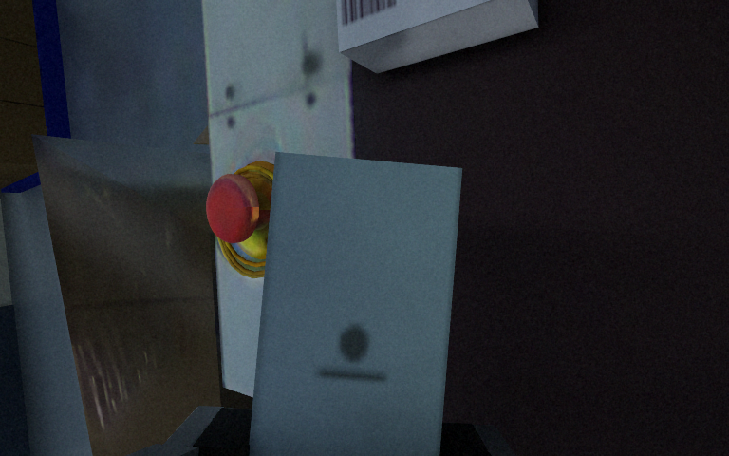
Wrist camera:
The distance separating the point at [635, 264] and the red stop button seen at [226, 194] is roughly 8.3 inches.
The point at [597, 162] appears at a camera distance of 5.9 inches.
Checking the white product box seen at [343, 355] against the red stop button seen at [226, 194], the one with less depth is the white product box.
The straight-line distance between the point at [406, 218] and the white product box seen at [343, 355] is 1.1 inches.
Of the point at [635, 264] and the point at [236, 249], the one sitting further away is the point at [236, 249].
